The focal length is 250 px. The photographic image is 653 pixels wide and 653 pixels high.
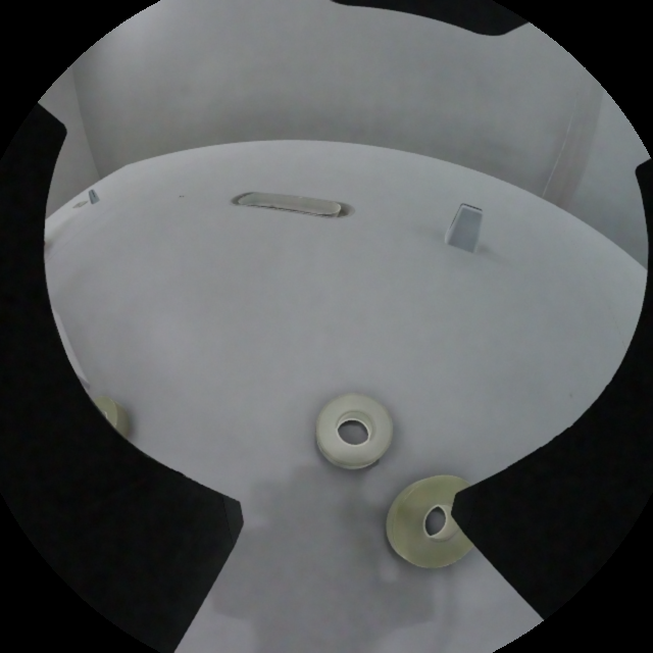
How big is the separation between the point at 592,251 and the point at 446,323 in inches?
24.55

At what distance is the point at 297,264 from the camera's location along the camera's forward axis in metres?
0.270

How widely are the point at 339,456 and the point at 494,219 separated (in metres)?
0.484

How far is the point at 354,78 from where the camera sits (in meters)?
0.901

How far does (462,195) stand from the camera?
44.3cm

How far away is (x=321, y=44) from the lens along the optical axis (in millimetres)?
766

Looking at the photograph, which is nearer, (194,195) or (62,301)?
(62,301)

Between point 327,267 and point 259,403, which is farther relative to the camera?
point 327,267

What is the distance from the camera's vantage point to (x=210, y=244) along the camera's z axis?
0.305m

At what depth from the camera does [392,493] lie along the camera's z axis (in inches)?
5.16

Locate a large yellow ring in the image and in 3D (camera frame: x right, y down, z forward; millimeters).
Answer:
(410,522), at (46, 108, 104)

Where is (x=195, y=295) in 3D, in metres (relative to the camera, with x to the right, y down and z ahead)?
(-0.139, -0.033, 0.242)

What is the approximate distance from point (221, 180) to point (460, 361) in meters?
0.606

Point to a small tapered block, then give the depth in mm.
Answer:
(465, 225), 275 mm

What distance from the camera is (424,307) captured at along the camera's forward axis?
229 millimetres

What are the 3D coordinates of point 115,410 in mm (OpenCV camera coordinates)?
(-164, 65, 140)

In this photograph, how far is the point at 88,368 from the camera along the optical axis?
0.592 feet

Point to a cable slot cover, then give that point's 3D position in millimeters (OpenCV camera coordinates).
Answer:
(324, 210), at (-3, -191, 387)

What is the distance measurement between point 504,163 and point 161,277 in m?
1.588

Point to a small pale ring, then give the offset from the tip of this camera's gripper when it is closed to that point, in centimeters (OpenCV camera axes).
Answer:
[339, 409], offset (-0.1, -1.1, 7.6)

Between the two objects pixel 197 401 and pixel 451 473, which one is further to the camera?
pixel 197 401
